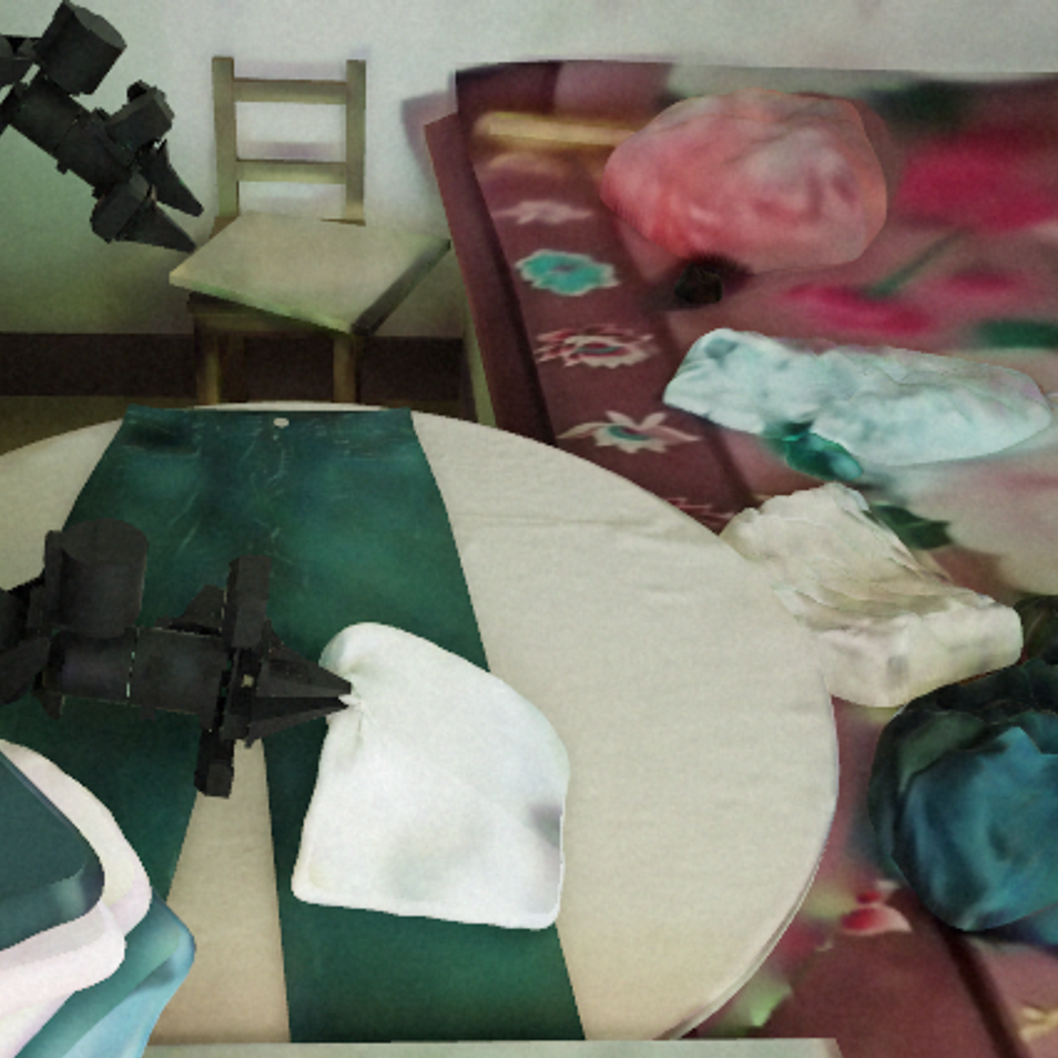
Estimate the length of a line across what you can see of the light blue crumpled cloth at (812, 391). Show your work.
Actual size ≈ 45.7 cm
Opposite edges: (679, 366), (1037, 433)
Size in pixels = √((1037 − 679)² + (433 − 366)²) = 364 px
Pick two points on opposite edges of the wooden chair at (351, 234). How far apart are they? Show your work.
Actual size ≈ 47.2 cm
Opposite edges: (211, 230), (440, 238)
Size in pixels = √((440 − 211)² + (238 − 230)²) = 229 px
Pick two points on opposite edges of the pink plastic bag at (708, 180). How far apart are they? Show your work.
Actual size ≈ 46.7 cm
Opposite edges: (603, 180), (886, 180)
Size in pixels = 886 − 603 = 283 px
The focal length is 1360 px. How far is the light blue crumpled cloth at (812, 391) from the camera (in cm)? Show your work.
Depth = focal length × actual size / size in pixels = 1360 × 45.7 / 364 = 170.7 cm
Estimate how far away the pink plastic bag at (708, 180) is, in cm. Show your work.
Depth = focal length × actual size / size in pixels = 1360 × 46.7 / 283 = 224.4 cm
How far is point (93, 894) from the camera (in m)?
0.622
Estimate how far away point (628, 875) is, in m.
1.051
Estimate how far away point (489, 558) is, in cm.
139.1
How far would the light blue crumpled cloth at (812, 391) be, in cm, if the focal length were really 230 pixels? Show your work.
Depth = focal length × actual size / size in pixels = 230 × 45.7 / 364 = 28.9 cm
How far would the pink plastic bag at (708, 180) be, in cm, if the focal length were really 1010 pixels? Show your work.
Depth = focal length × actual size / size in pixels = 1010 × 46.7 / 283 = 166.7 cm
